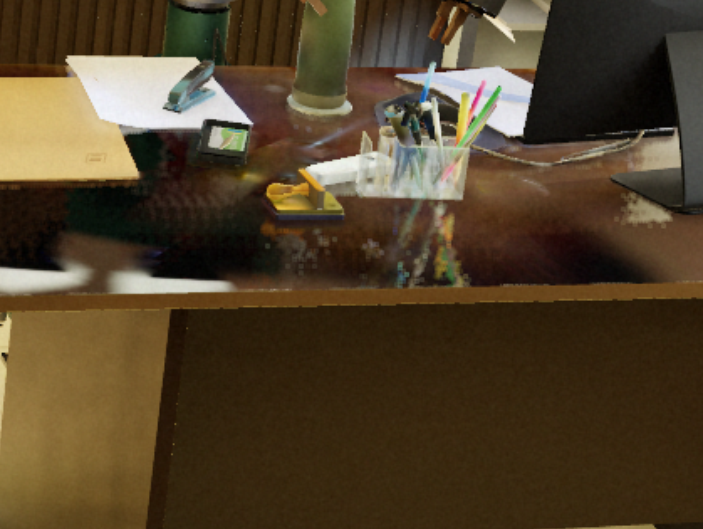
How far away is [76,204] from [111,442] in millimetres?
347

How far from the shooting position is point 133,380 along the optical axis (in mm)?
4284

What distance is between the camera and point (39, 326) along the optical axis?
15.534ft

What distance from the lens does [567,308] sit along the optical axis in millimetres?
4428

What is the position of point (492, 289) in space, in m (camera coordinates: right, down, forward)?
(0.190, 0.034, 4.211)

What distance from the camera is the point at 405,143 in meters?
4.44

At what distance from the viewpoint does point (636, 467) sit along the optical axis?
4.58 m

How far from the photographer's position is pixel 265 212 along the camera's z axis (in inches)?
171.64

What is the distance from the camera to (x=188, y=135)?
4.61 meters

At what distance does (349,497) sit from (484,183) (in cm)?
51.2

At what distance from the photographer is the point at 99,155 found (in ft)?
14.64

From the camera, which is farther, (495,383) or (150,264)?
(495,383)

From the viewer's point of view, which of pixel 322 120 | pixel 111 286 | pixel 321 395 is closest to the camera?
pixel 111 286

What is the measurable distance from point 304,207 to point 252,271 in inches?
8.92

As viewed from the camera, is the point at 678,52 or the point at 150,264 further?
the point at 678,52

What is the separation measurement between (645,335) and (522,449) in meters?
0.24

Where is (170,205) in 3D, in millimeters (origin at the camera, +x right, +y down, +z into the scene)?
(-251, -81, 4337)

